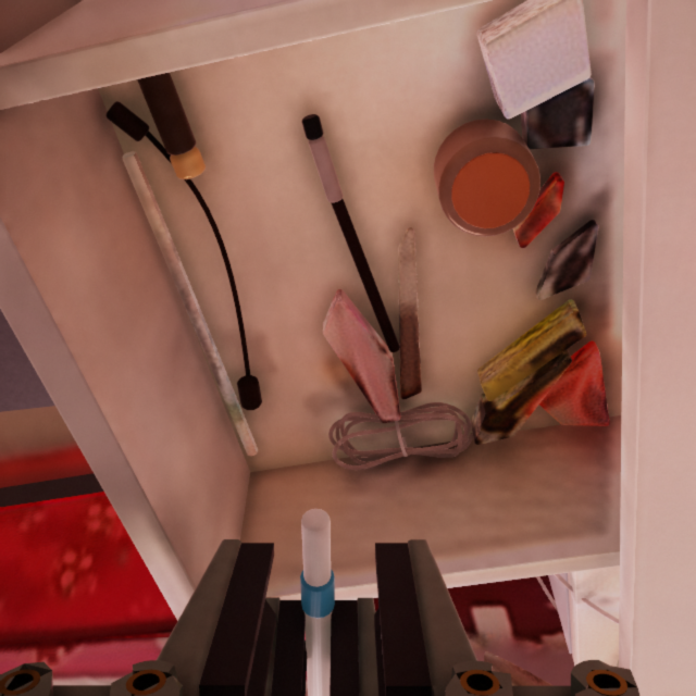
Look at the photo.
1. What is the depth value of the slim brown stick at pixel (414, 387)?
Approximately 400mm.
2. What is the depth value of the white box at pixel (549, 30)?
Approximately 274mm.
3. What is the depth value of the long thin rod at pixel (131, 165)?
Approximately 323mm.
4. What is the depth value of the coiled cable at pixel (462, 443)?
Approximately 412mm.
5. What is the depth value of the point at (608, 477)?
Approximately 381mm.
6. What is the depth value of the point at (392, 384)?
Approximately 389mm.
